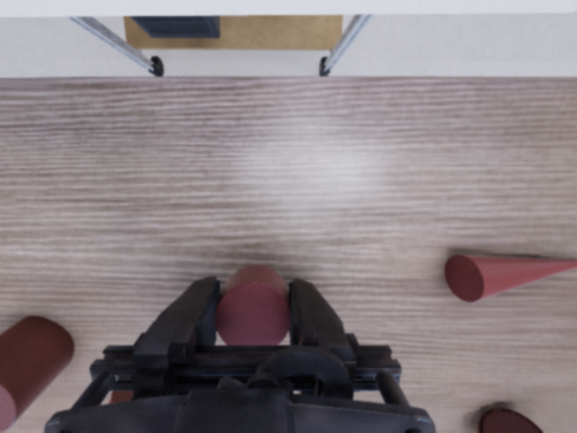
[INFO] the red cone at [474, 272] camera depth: 14 cm
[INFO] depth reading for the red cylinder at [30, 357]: 13 cm
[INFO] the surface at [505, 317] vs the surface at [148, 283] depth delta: 2 cm
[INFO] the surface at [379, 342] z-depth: 17 cm
